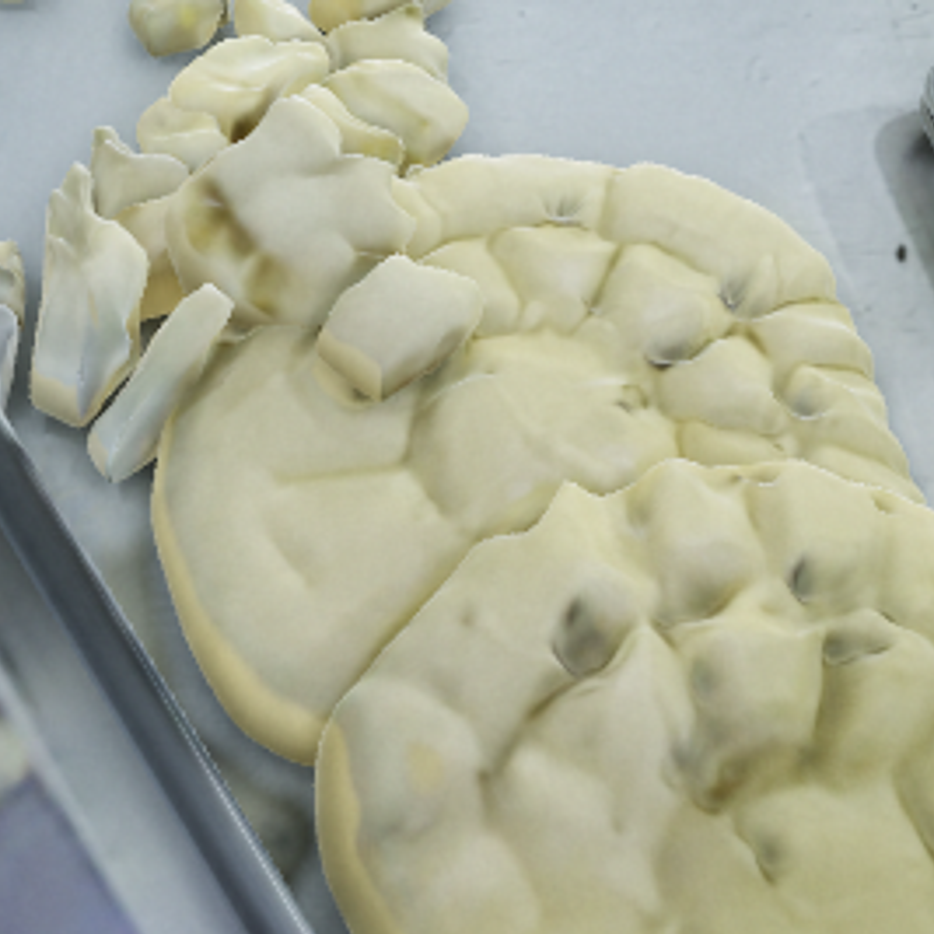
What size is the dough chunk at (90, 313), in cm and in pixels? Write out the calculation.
True size ≈ 9.4 cm
Edge pixels: (80, 426), (99, 217)
Apparent size = √((99 - 80)² + (426 - 217)²) = 210 px
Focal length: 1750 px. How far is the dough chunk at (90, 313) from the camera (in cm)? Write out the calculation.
Distance = focal length × true size / apparent size = 1750 × 9.4 / 210 = 78.3 cm
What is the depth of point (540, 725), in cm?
65.2
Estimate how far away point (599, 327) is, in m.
0.783
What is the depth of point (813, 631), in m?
0.670
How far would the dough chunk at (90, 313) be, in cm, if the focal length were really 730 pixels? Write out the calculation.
Distance = focal length × true size / apparent size = 730 × 9.4 / 210 = 32.7 cm
